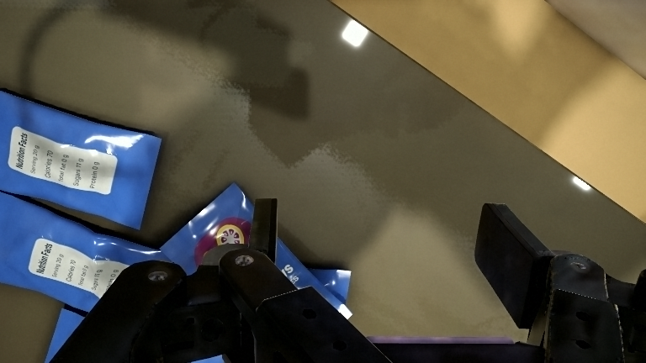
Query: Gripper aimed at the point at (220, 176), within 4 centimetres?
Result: nope
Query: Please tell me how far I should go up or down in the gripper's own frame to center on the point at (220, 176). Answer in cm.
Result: The up/down offset of the point at (220, 176) from the tool axis, in the tool frame, is 1.3 centimetres down.
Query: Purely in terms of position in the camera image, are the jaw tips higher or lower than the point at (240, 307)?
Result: The jaw tips are higher in the camera image.
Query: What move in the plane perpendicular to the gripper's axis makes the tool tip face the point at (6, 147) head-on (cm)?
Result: Needs 16.0 centimetres left and 0.5 centimetres up to point at the point at (6, 147).
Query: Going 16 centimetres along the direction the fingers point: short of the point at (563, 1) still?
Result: yep
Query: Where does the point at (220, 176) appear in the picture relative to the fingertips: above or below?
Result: The point at (220, 176) appears above the fingertips in the picture.
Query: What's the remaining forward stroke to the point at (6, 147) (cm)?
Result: I'd say 7.5 centimetres.
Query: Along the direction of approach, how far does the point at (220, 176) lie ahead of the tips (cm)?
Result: Roughly 8.1 centimetres.
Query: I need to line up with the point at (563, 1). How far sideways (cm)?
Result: Roughly 17.3 centimetres right.
